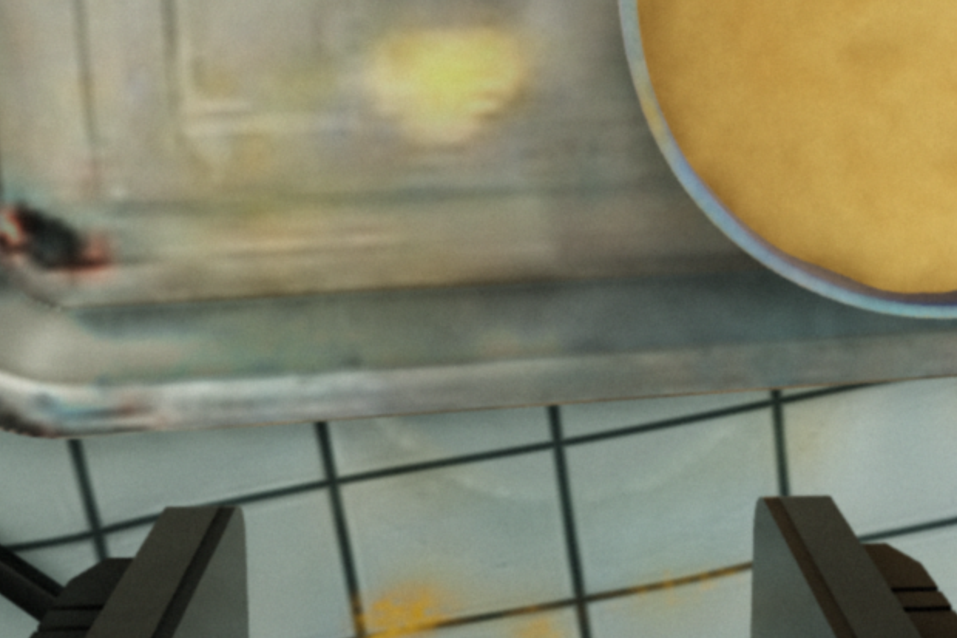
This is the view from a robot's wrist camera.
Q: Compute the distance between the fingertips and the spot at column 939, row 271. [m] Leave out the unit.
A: 0.137
